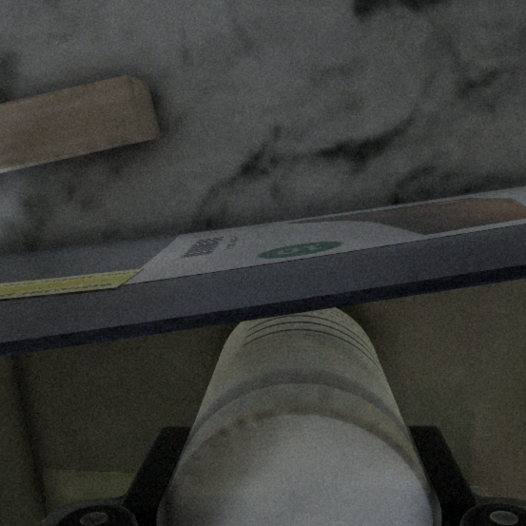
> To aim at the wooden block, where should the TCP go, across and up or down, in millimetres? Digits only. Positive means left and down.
[70, -67]
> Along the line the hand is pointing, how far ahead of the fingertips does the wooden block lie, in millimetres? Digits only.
37
